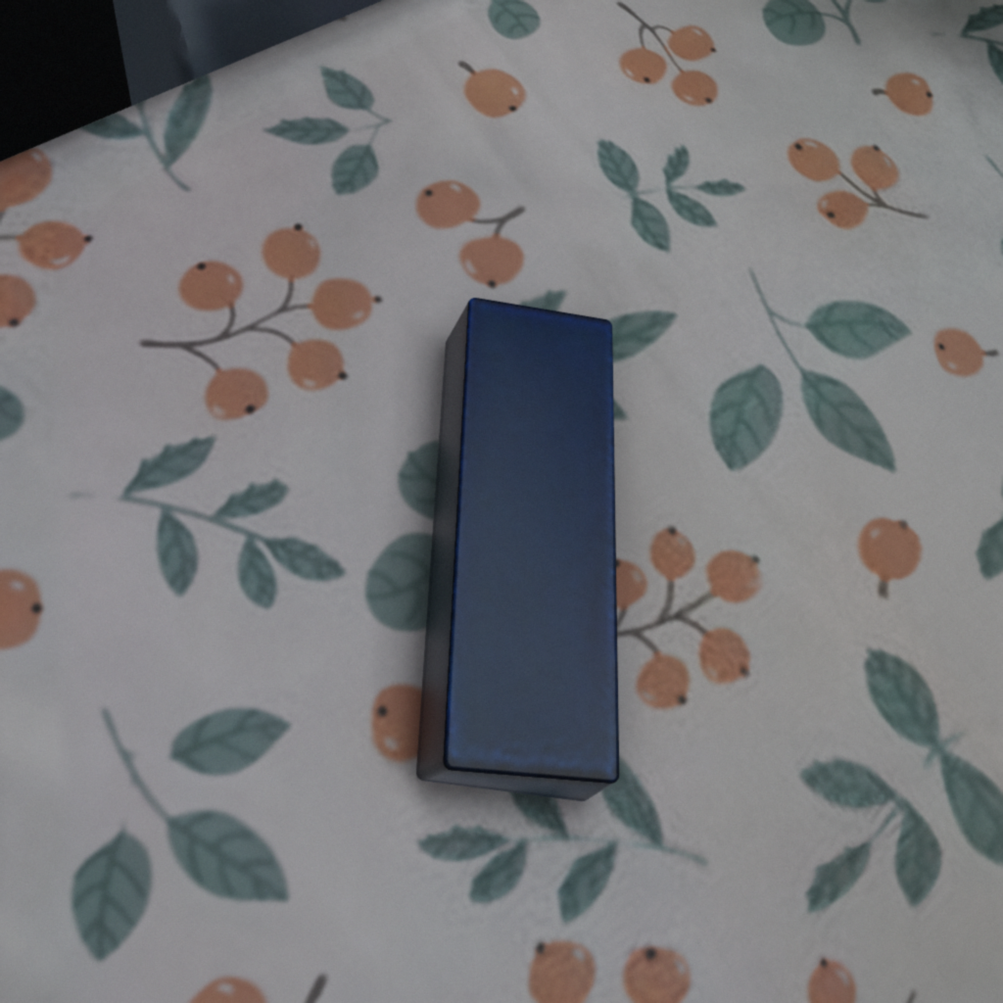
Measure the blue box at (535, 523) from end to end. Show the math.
Physical size ≈ 15.7 cm
Edges: (518, 790), (550, 309)
Size in pixels = √((550 − 518)² + (790 − 309)²) = 482 px
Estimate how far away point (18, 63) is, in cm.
44.0
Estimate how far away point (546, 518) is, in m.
0.319
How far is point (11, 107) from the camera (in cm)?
45.6
